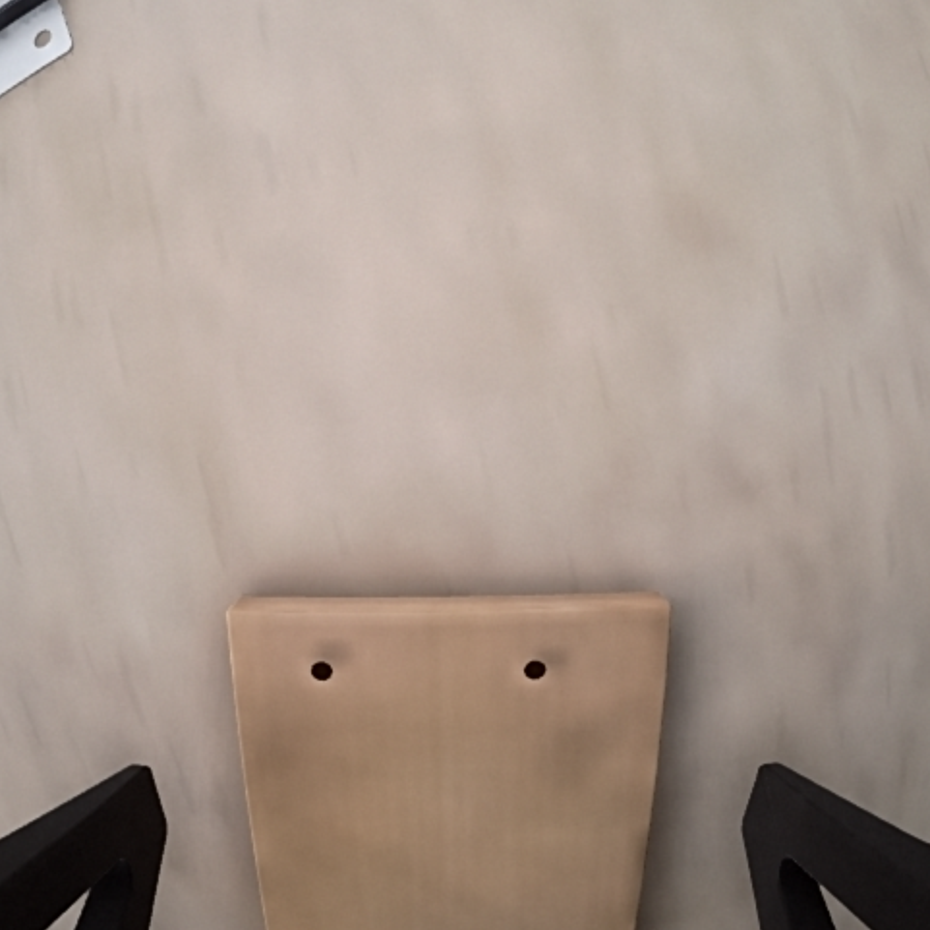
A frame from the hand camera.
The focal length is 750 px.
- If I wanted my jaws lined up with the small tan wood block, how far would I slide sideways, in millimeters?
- 11 millimetres to the right.
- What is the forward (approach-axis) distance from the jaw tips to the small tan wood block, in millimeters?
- 11 millimetres.
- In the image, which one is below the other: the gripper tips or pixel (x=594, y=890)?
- Pixel (x=594, y=890).
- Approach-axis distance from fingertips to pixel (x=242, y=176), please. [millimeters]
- 40 millimetres.
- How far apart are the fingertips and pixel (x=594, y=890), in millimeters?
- 37 millimetres.
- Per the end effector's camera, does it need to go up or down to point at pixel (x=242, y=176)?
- Up.
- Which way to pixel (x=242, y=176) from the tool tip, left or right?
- Left.
